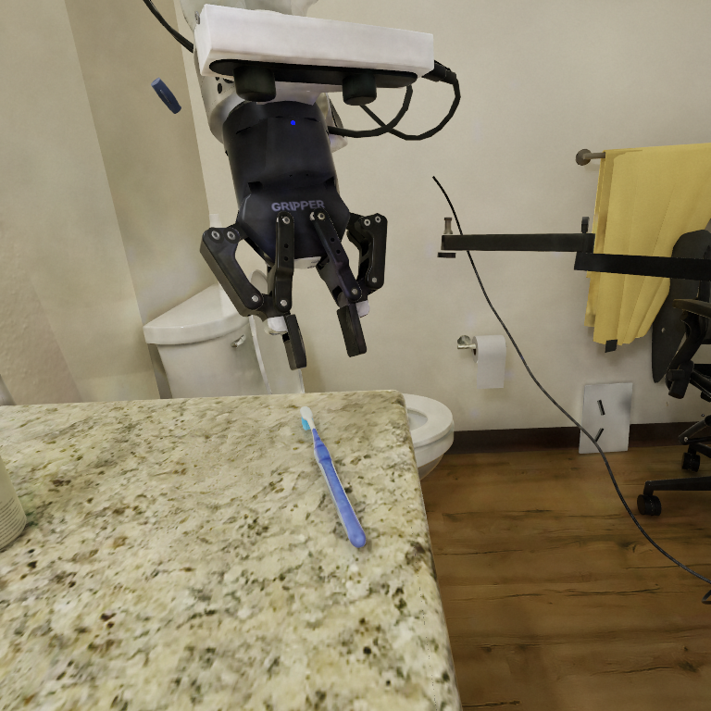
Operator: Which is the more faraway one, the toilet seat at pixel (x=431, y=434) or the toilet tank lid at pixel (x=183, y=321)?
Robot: The toilet seat.
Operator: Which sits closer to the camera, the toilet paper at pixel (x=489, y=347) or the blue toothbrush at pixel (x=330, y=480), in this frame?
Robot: The blue toothbrush.
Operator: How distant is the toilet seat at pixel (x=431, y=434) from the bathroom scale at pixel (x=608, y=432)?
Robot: 995 mm.
